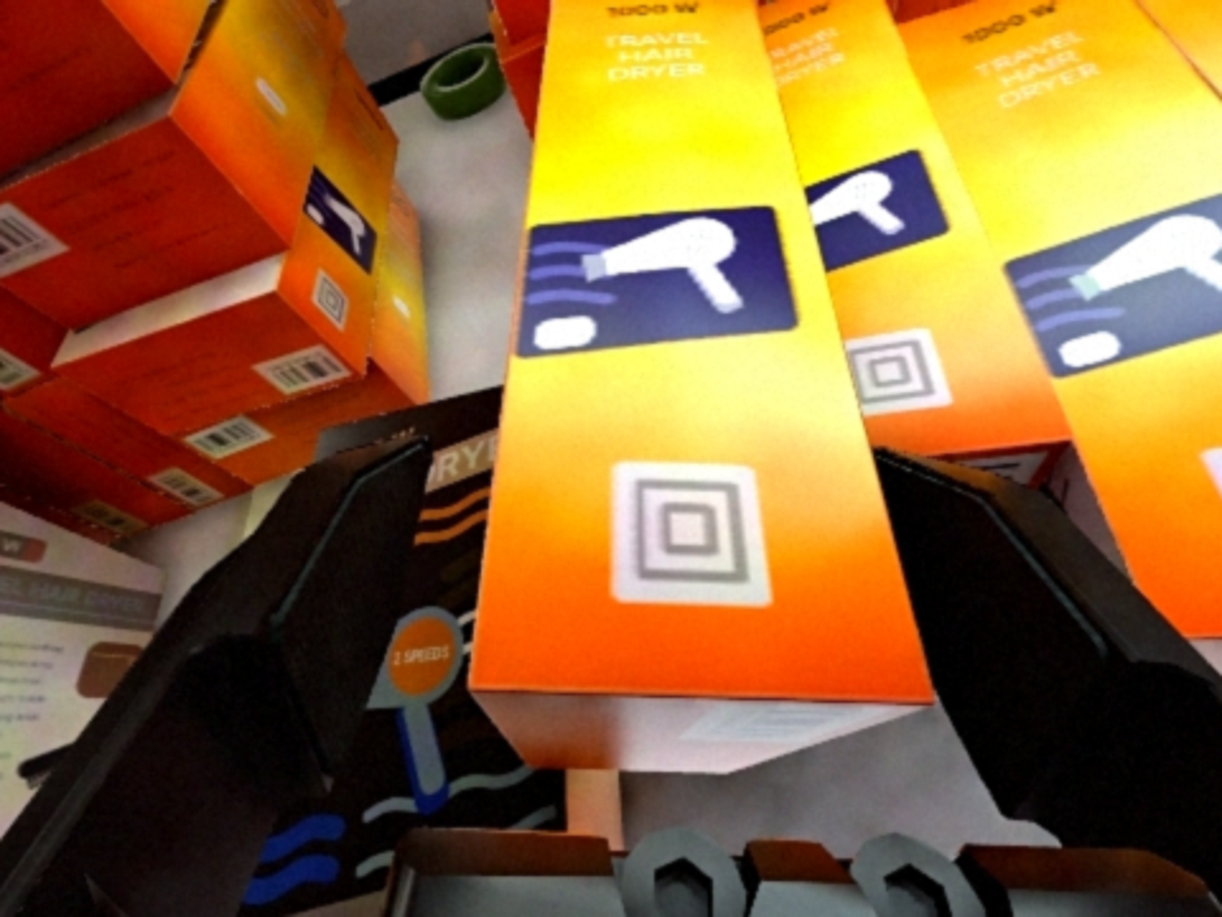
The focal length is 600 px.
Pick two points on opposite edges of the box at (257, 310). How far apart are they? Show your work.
Actual size ≈ 18.4 cm
Edge pixels: (147, 425), (394, 169)
Apparent size = √((394 − 147)² + (425 − 169)²) = 356 px
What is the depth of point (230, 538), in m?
0.348
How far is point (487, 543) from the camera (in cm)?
7.9
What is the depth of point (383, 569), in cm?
8.3
